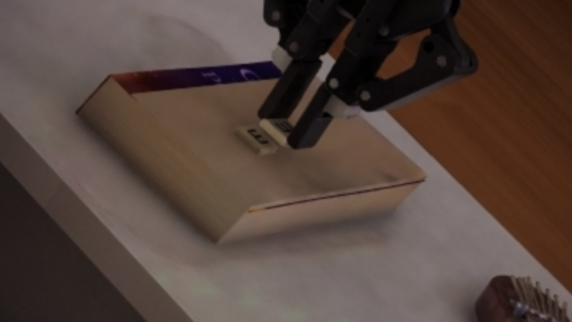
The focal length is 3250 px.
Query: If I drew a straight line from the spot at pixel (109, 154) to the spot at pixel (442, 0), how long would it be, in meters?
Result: ~0.2 m
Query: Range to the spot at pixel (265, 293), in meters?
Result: ~1.6 m
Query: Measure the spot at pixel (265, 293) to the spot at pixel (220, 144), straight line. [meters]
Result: ~0.1 m
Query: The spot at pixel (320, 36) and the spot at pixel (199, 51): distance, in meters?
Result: ~0.2 m
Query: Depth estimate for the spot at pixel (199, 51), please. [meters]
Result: ~1.8 m
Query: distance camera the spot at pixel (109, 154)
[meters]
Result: ~1.6 m
